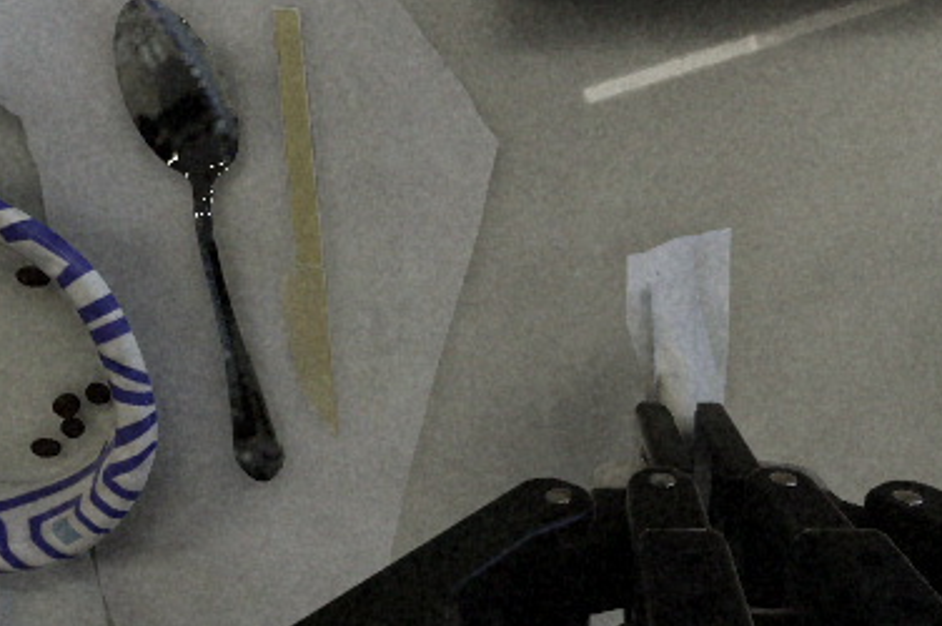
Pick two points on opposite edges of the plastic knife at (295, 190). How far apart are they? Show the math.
Physical size ≈ 13.9 cm
Endpoints: (280, 7), (314, 413)
Size in the image = √((314 - 280)² + (413 - 7)²) = 407 px
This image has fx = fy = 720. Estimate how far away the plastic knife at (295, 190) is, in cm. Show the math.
Distance = focal length · physical size / size in the image = 720 · 13.9 / 407 = 24.6 cm
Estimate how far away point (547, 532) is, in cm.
11.0
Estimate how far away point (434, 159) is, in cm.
24.7
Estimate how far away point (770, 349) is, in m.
0.27
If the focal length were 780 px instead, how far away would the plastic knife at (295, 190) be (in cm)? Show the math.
Distance = focal length · physical size / size in the image = 780 · 13.9 / 407 = 26.6 cm
